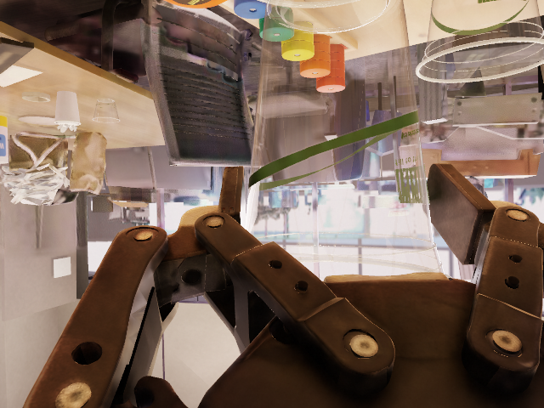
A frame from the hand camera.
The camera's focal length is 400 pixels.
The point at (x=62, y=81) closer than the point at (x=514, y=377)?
no

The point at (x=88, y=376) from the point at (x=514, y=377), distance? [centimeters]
Roughly 7.3 centimeters in a straight line.

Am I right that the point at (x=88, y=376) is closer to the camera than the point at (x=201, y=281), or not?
yes

